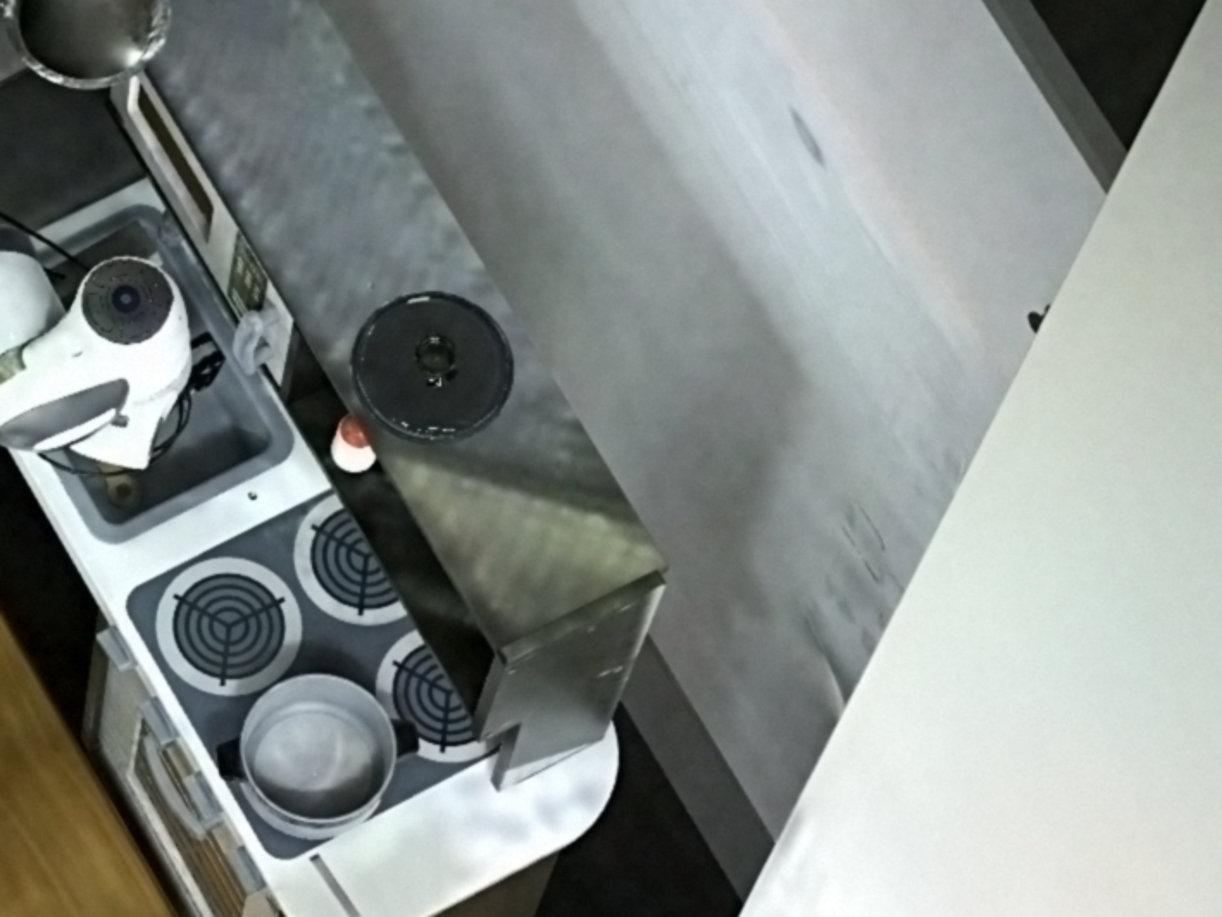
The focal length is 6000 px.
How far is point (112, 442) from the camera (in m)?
4.66
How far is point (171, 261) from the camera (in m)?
4.91
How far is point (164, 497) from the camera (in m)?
4.92
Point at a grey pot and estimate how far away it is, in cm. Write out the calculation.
Pixel: (309, 766)
Edge pixels: (264, 820), (363, 688)
Span in the image = sqrt((363 - 264)**2 + (820 - 688)**2) = 165 px
Physical span ~ 13.0 cm
Depth = focal length * physical span / span in the image = 6000 * 13.0 / 165 = 472.7 cm
